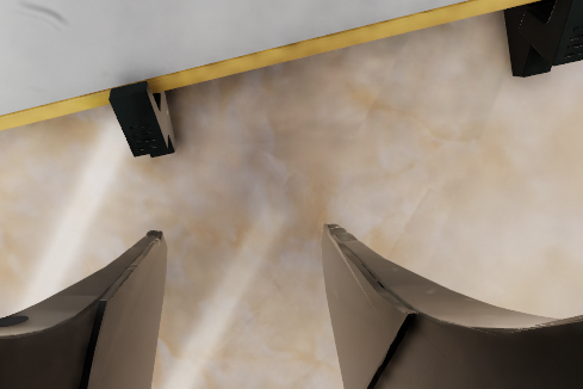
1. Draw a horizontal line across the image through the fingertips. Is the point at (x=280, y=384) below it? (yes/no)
Yes.
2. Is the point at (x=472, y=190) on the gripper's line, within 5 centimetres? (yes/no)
No.
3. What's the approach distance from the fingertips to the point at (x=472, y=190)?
~3.0 centimetres.
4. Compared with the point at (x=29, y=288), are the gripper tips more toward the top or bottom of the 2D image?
Top.
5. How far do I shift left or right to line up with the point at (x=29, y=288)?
9.5 centimetres left.
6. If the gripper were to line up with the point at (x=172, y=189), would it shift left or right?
Left.
